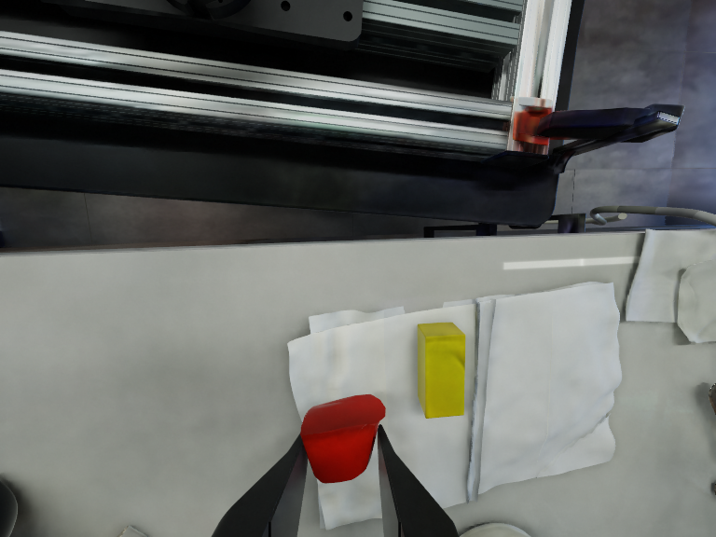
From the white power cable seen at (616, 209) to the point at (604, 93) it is 122.0 cm.
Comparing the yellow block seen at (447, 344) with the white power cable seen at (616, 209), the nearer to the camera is the yellow block.
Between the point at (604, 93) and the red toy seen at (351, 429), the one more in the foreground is the red toy seen at (351, 429).
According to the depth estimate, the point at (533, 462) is 25.5 cm from the camera.
